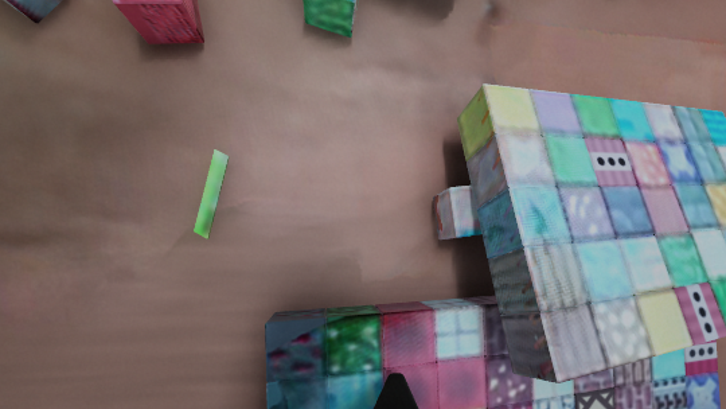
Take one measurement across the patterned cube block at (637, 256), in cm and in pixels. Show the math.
True size ≈ 9.9 cm
Opposite edges: (593, 97), (665, 353)
Size in the image = √((665 - 593)² + (353 - 97)²) = 266 px
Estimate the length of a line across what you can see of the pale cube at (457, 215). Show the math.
True size ≈ 2.0 cm
Opposite edges: (453, 187), (460, 236)
Size in the image = √((460 - 453)² + (236 - 187)²) = 49 px
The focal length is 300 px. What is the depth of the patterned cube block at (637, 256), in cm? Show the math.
Distance from the camera = focal length × true size / size in the image = 300 × 9.9 / 266 = 11.2 cm
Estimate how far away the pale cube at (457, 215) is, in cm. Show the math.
Distance from the camera = focal length × true size / size in the image = 300 × 2.0 / 49 = 12.2 cm
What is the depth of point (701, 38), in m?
0.177
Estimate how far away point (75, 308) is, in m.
0.108
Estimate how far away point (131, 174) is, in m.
0.113
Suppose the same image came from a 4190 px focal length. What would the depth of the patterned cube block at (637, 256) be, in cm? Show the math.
Distance from the camera = focal length × true size / size in the image = 4190 × 9.9 / 266 = 155.9 cm
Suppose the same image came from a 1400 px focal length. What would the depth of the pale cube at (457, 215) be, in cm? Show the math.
Distance from the camera = focal length × true size / size in the image = 1400 × 2.0 / 49 = 57.1 cm
